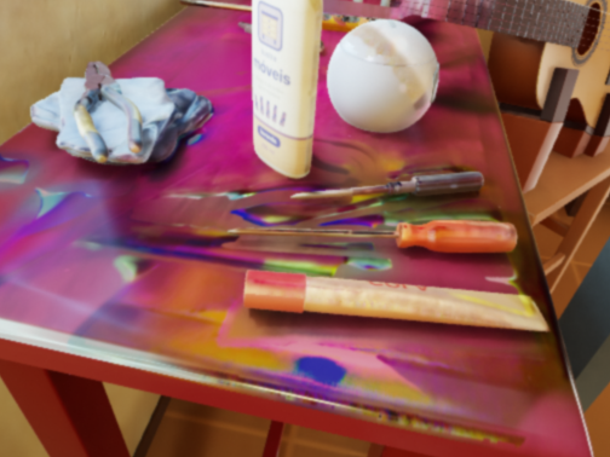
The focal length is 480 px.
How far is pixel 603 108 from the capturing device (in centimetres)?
101.1

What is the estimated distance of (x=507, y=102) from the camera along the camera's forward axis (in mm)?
873

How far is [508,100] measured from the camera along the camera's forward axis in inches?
33.96

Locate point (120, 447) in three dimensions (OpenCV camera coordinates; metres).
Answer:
(-0.213, 0.254, 0.557)

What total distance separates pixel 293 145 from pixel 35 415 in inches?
13.57

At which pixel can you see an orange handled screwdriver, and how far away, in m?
(499, 236), 0.317 m

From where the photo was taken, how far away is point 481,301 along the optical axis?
28.0cm

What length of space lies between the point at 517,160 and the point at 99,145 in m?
0.781

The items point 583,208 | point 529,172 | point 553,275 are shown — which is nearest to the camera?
point 529,172

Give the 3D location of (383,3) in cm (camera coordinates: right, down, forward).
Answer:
(8.5, -24.4, 52.1)

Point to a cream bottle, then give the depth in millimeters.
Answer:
(289, 68), 328 millimeters

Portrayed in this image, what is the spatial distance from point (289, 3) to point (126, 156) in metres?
0.161

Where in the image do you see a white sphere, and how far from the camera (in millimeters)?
(377, 75), 409 millimeters

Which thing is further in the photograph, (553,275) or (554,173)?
(553,275)

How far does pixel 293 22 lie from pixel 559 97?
0.666 m

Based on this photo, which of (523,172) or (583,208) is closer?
(523,172)

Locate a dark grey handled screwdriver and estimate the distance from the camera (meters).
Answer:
(421,189), 0.370 meters

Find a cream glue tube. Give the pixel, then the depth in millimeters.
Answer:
(320, 296), 269 millimeters

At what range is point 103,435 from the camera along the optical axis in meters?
0.509

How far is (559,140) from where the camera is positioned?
1047 millimetres

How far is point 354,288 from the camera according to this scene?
0.896 feet

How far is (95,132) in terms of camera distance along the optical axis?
13.63 inches
